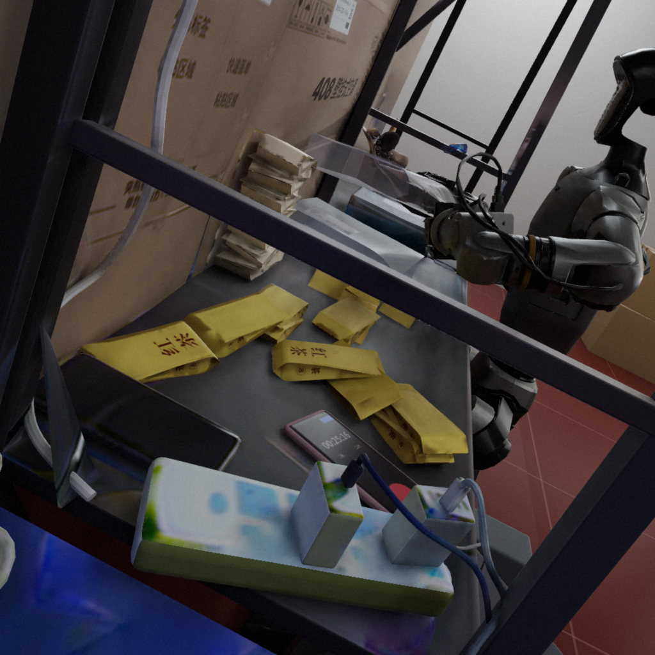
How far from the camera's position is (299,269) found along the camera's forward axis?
3.375 feet

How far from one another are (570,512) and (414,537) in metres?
0.117

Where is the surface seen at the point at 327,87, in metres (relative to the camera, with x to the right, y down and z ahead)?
(-0.001, -0.382, 1.017)

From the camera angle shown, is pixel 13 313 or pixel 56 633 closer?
pixel 56 633

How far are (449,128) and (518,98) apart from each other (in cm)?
26.9

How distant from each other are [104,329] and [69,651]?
0.323 m

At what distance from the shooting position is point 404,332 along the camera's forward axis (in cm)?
98.8

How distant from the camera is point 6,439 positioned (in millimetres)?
435

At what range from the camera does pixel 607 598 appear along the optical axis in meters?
2.013

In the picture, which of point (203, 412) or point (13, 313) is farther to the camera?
point (203, 412)

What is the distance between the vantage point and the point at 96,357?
0.572 metres

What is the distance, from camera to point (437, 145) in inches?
54.79

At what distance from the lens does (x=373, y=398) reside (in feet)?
2.233

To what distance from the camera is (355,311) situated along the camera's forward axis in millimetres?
903

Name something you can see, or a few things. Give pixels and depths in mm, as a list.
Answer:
- white power cord (158, 129): 409 mm
- white charger (313, 520): 419 mm
- white power strip (237, 525): 427 mm
- yellow sachet (451, 439): 655 mm
- clear plastic box (335, 165): 1078 mm

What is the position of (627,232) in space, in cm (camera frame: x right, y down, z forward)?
(37.0, -11.7, 78.6)

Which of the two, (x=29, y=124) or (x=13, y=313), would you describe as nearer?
(x=29, y=124)

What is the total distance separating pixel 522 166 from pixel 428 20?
0.360m
